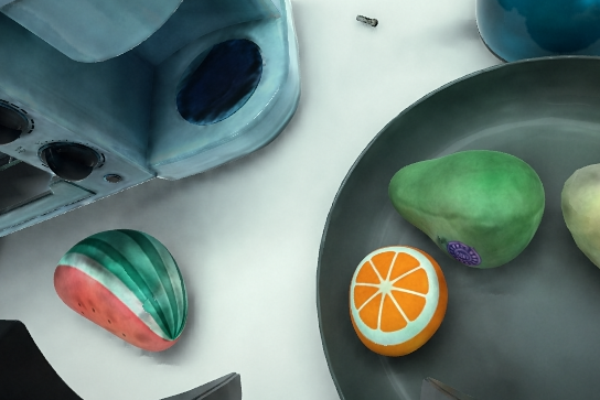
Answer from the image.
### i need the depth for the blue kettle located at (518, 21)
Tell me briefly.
Looks like 10.8in.

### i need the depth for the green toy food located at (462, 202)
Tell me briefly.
Looks like 8.6in.

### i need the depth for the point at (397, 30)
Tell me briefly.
Looks like 14.4in.

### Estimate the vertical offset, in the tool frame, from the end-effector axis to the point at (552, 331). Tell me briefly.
You'd move 1.8in down.

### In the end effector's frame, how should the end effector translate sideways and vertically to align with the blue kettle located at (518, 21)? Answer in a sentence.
It's 4.5in to the right and 3.8in up in the gripper's frame.

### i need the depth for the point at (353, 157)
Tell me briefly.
Looks like 13.0in.

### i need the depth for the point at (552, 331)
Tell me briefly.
Looks like 9.1in.

